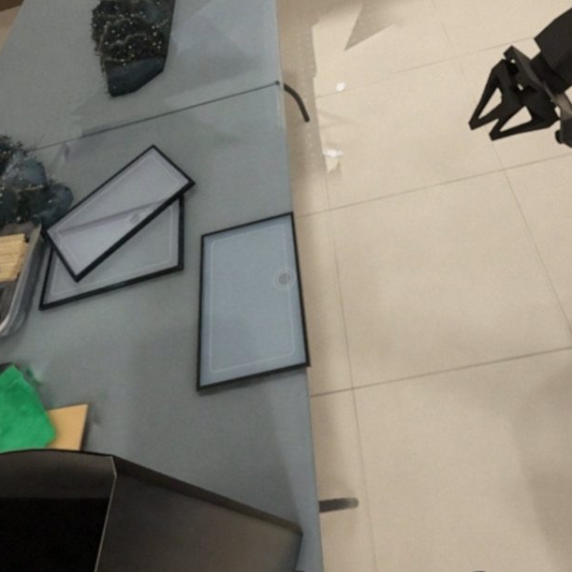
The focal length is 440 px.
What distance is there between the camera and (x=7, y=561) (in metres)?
0.35

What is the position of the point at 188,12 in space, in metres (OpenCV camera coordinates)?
(-0.229, -0.664, 1.019)

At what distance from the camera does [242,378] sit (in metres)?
0.59

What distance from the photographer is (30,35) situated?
1.20 metres

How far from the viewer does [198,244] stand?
0.71 meters

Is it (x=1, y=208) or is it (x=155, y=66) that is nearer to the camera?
(x=1, y=208)

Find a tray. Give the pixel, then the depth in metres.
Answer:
[13,307], 0.731 metres

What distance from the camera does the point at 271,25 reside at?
0.90 m

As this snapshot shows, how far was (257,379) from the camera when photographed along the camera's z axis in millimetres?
593

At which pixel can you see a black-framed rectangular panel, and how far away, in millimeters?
(257, 329), 611 millimeters

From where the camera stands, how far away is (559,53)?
1.333 feet

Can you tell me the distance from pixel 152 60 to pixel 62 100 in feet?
0.77

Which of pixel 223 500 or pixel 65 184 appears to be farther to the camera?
pixel 65 184

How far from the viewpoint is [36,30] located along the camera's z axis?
1.20 metres

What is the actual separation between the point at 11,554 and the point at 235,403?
0.27m

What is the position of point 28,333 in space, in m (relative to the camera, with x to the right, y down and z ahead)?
(-0.378, 0.059, 0.753)

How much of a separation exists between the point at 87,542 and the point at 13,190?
62.9cm

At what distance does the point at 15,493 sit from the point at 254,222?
1.428 ft

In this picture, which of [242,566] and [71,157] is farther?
[71,157]
